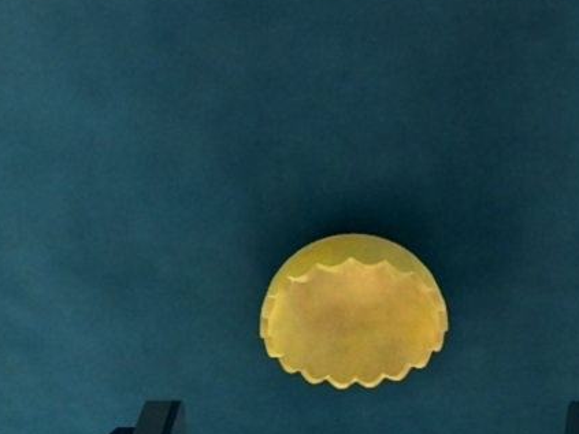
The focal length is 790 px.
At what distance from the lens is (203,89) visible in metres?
0.175

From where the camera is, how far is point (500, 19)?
0.162 m

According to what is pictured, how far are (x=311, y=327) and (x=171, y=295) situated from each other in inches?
1.56

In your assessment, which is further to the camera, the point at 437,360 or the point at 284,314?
the point at 437,360

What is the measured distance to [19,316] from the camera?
0.742 ft

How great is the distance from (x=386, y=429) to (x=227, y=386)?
0.182ft

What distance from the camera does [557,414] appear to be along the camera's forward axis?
0.252 m

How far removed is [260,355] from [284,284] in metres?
0.054

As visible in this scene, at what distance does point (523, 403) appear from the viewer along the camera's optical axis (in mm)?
248

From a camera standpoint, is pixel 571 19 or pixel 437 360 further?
pixel 437 360

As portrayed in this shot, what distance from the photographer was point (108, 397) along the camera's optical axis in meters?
0.250

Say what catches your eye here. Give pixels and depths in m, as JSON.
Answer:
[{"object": "yellow round shell", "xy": [346, 308], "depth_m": 0.217}]

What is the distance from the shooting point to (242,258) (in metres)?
0.209

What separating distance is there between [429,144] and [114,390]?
0.130 metres

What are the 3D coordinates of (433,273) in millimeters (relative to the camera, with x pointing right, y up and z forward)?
(39, -15, 211)

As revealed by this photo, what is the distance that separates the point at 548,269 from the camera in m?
0.209

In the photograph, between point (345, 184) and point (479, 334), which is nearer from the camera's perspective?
point (345, 184)

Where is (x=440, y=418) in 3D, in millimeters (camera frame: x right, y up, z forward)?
(49, -65, 254)
